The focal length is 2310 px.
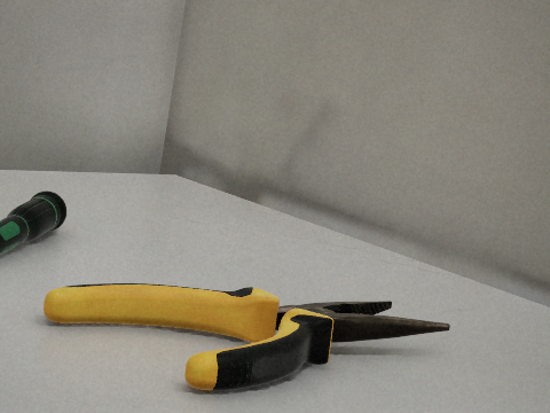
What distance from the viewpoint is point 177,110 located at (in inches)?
50.29

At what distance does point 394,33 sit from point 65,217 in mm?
198

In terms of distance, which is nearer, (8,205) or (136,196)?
(8,205)

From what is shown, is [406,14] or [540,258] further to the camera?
[406,14]

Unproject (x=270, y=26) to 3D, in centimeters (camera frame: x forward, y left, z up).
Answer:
(121.6, 0.2, 9.4)

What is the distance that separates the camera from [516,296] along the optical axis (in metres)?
1.069

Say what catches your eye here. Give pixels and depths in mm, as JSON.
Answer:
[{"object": "pliers", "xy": [213, 311], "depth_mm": 889}]

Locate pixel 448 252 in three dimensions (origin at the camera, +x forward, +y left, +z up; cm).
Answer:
(110.7, -8.3, -2.2)

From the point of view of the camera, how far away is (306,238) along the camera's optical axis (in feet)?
3.740

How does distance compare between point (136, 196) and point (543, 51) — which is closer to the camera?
point (543, 51)

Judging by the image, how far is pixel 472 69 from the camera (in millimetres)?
1097

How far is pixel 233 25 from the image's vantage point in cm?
124.0

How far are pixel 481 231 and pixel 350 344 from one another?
192 millimetres

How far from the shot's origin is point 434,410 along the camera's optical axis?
2.721ft

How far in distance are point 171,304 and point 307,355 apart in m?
0.062

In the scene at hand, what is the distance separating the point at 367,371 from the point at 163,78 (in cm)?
43.4

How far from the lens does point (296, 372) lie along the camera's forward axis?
855 mm

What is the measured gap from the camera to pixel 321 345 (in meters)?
0.867
